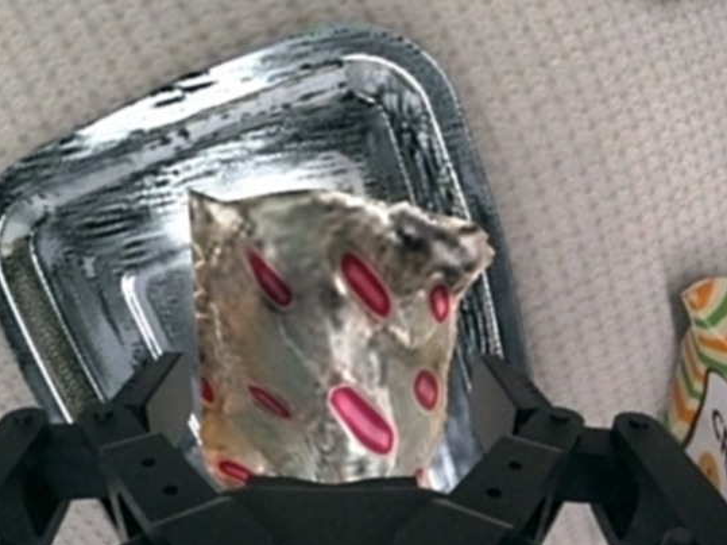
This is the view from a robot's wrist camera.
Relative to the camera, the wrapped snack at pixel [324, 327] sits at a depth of 14.2 centimeters.
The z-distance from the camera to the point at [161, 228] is 17.0 centimeters.
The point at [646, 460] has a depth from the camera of 8.4 centimeters.
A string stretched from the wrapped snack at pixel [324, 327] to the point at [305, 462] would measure 5.1 centimeters.
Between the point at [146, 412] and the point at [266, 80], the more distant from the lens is the point at [266, 80].
